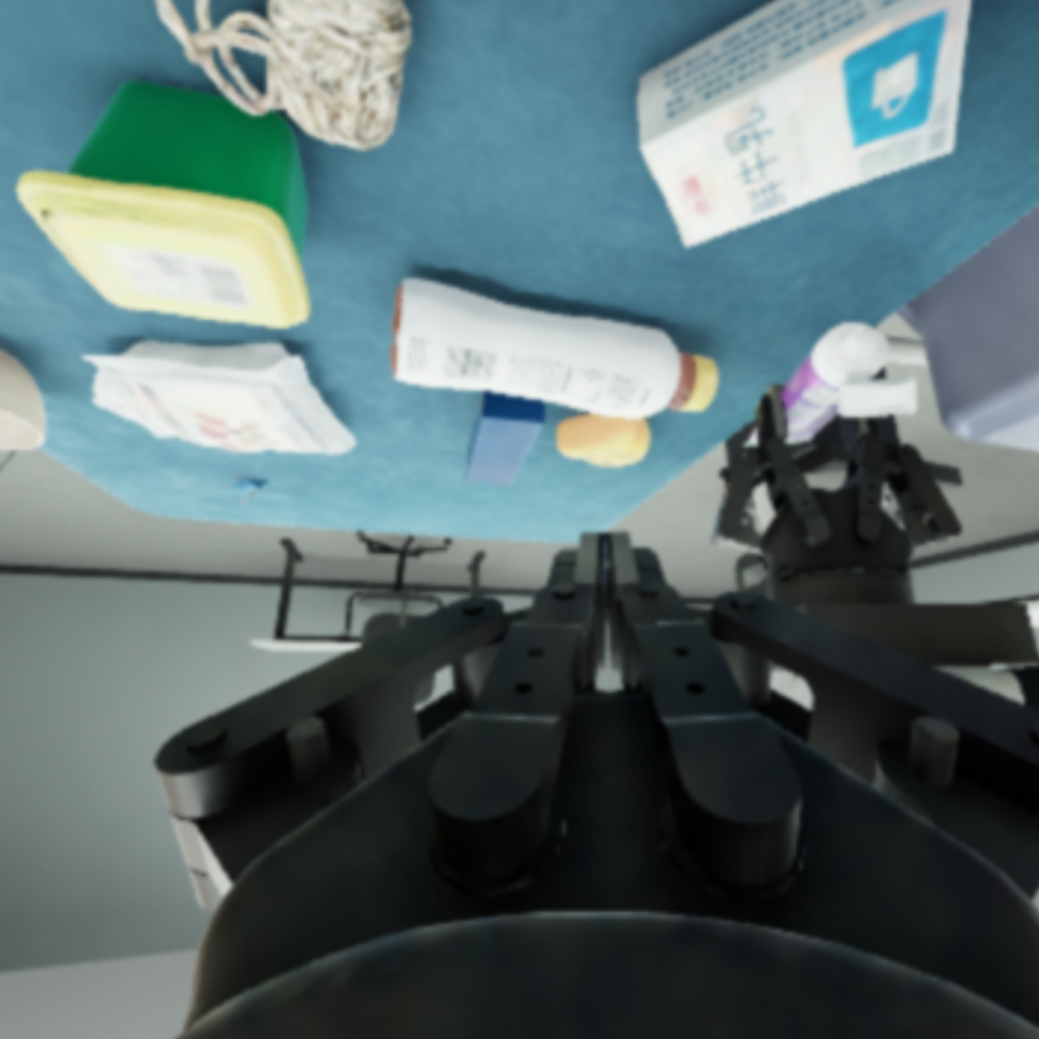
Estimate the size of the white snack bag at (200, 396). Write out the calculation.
True size ≈ 16.9 cm
Endpoints: (95, 394), (319, 399)
Size in the image = √((319 − 95)² + (399 − 394)²) = 224 px
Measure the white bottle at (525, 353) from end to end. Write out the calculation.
True size ≈ 20.3 cm
Endpoints: (394, 327), (695, 387)
Size in the image = √((695 − 394)² + (387 − 327)²) = 307 px
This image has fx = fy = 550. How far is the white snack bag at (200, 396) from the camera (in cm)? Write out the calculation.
Distance from the camera = focal length × true size / size in the image = 550 × 16.9 / 224 = 41.5 cm
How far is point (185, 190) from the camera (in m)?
0.207
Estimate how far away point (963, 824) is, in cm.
6.7
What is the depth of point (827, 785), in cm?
6.6
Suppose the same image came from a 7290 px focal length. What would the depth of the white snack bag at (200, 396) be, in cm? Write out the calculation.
Distance from the camera = focal length × true size / size in the image = 7290 × 16.9 / 224 = 550.0 cm
